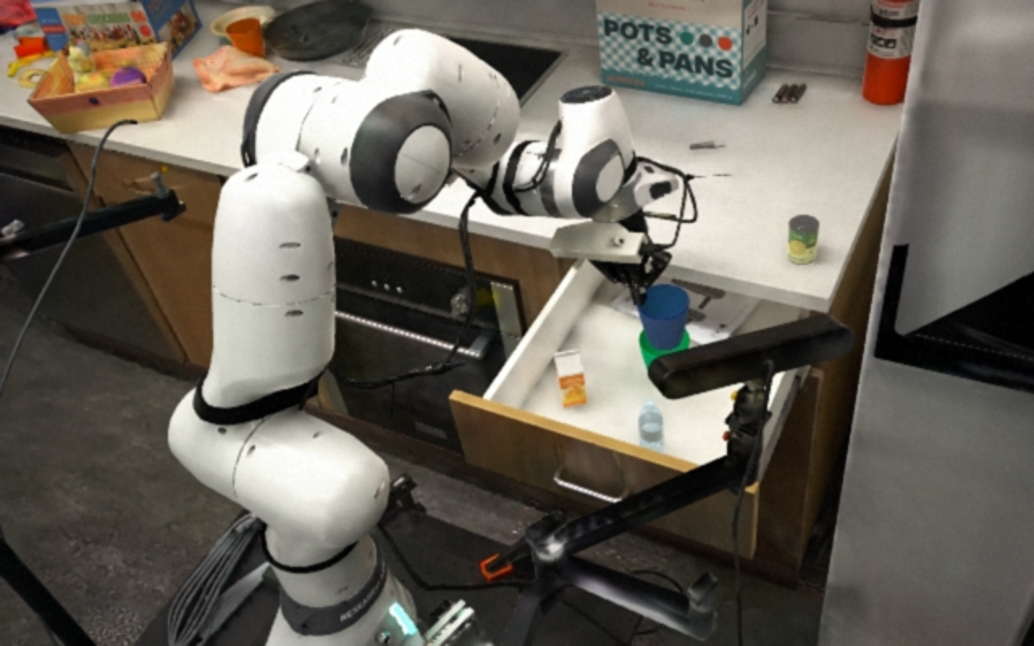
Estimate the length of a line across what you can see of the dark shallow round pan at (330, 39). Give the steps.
Physical size ≈ 24.3 cm
Edges: (269, 47), (369, 13)
Apparent size = √((369 - 269)² + (47 - 13)²) = 106 px
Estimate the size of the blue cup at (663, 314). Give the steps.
Physical size ≈ 10.1 cm
Edges: (663, 284), (663, 350)
Apparent size = 350 - 284 = 66 px
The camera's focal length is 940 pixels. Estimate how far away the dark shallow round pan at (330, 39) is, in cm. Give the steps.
Distance = focal length · physical size / apparent size = 940 · 24.3 / 106 = 215.5 cm
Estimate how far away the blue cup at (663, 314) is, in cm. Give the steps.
Distance = focal length · physical size / apparent size = 940 · 10.1 / 66 = 143.8 cm
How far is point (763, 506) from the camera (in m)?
1.792
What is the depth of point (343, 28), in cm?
220.9
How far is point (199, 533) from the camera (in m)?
2.297
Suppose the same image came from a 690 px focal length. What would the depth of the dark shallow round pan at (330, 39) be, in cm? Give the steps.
Distance = focal length · physical size / apparent size = 690 · 24.3 / 106 = 158.2 cm
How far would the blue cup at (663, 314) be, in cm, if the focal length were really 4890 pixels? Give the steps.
Distance = focal length · physical size / apparent size = 4890 · 10.1 / 66 = 748.3 cm
